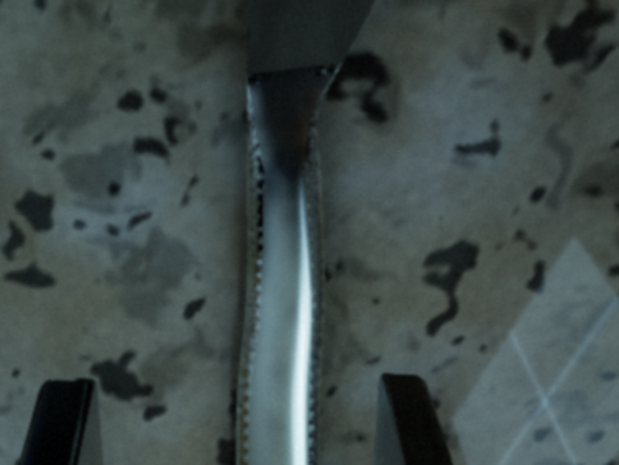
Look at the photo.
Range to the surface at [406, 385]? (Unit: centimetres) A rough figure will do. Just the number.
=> 14
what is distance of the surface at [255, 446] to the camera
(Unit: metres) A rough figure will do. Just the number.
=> 0.19
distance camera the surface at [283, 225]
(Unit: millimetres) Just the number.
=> 169
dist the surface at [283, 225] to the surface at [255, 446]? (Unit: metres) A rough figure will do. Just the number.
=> 0.05
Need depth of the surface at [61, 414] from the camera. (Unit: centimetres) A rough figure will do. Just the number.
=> 13
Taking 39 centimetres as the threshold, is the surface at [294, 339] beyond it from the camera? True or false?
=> False.
